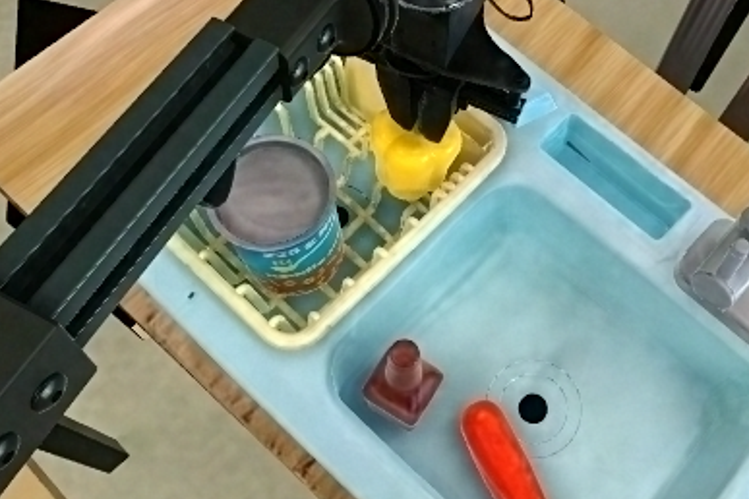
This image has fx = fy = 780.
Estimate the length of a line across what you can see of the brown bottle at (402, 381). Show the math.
Physical size: about 3.5 cm
Opposite edges: (376, 365), (431, 400)
Size in pixels = sqrt((431 - 376)^2 + (400 - 365)^2) = 65 px
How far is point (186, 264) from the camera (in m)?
0.419
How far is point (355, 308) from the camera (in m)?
0.425
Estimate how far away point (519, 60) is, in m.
0.499
